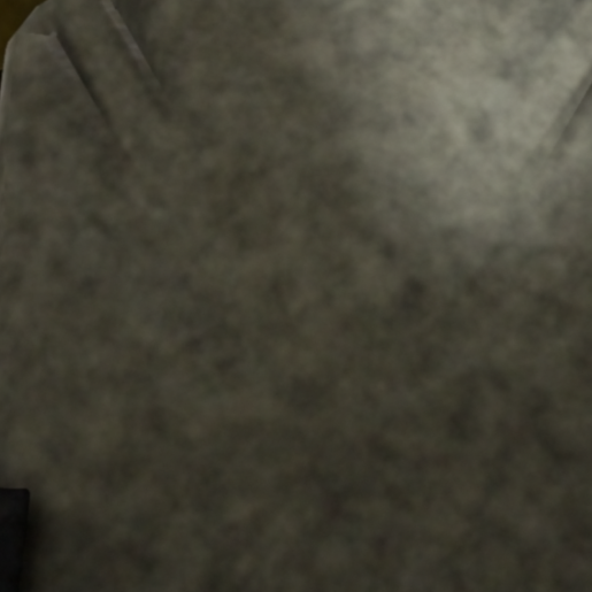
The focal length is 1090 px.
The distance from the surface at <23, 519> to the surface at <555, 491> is 0.04 m.
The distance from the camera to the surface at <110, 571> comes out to 0.10 m.
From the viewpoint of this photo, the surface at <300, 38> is 0.11 m away.
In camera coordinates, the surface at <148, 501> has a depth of 0.10 m.
